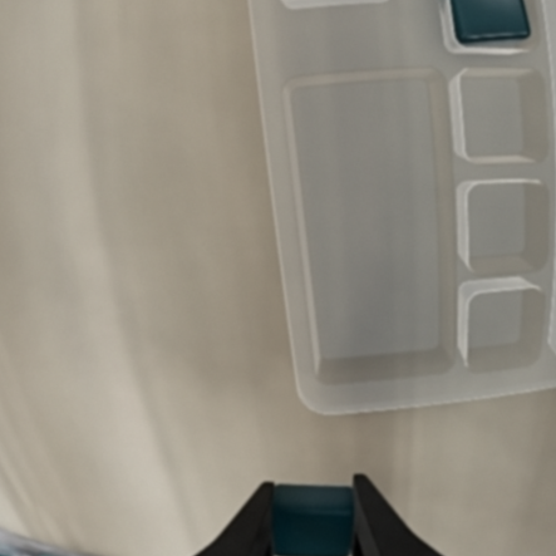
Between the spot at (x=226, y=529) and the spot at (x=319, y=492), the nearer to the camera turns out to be the spot at (x=226, y=529).
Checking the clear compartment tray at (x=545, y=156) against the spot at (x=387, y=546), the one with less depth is the spot at (x=387, y=546).
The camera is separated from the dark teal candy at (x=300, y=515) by 95 mm.
